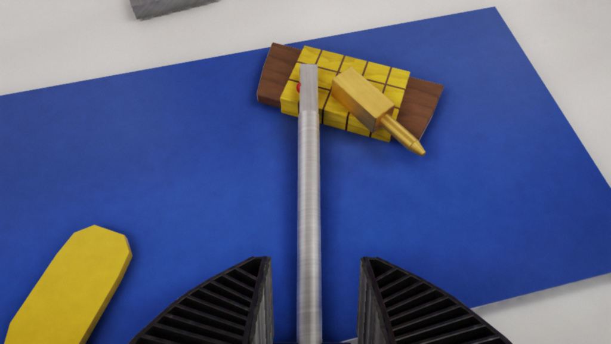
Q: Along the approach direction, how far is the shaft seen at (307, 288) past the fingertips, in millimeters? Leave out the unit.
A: 15
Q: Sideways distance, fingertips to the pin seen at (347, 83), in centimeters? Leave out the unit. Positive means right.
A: +1.3
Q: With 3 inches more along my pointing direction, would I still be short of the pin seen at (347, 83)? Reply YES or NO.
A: NO
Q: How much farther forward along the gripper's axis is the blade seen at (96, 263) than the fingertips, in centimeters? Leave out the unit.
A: 2.6
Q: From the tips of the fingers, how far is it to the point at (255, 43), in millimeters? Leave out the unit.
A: 131
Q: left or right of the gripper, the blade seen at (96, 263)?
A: left
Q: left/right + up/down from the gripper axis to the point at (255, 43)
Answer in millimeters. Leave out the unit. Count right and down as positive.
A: (-26, -62)
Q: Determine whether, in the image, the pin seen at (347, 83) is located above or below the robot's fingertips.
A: above
